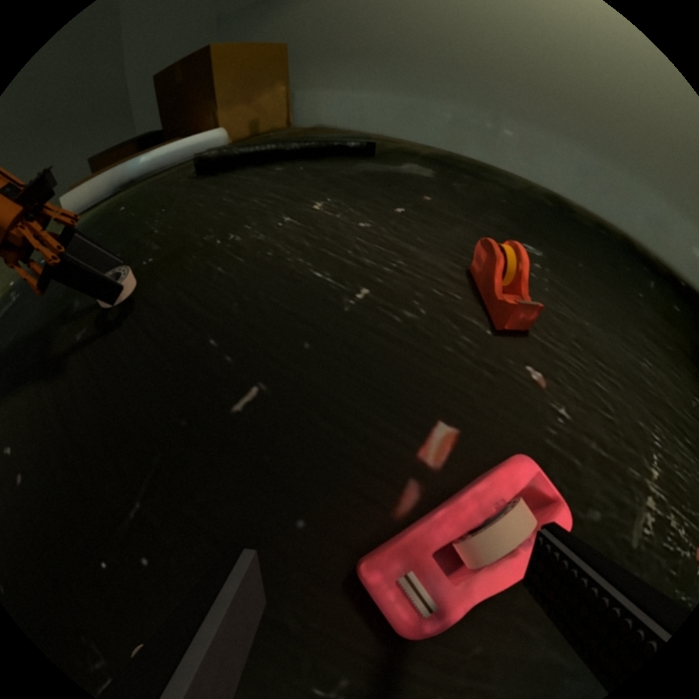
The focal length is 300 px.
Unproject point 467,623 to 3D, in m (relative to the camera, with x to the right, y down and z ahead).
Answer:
(0.062, 0.145, 0.100)

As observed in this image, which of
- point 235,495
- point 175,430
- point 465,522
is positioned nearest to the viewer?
point 465,522

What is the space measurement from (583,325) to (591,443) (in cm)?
14.1

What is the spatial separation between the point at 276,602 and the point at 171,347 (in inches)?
7.71

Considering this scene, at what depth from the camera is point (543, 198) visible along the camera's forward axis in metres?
0.498

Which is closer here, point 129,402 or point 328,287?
point 129,402

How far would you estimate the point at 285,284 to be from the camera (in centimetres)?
26.0

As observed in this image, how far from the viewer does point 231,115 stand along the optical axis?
650 mm

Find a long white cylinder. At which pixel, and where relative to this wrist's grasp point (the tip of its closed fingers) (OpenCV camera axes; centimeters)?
(191,145), offset (-43.4, -60.0, 51.4)

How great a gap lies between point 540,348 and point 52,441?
42.1cm

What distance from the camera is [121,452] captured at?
0.153 metres

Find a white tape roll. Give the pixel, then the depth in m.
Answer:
(478, 545), 0.100 m

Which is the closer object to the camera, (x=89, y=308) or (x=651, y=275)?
(x=89, y=308)

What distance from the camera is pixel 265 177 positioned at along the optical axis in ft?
1.513

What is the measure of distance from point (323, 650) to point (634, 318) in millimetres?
464

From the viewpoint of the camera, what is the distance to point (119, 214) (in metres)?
0.406

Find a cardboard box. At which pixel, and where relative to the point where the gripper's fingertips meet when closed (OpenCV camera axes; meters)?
[201, 91], offset (-0.459, -0.835, 0.508)

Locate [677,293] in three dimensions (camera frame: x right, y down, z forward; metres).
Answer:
(0.675, -0.114, 0.333)

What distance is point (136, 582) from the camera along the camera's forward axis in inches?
4.01

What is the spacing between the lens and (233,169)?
50.9cm
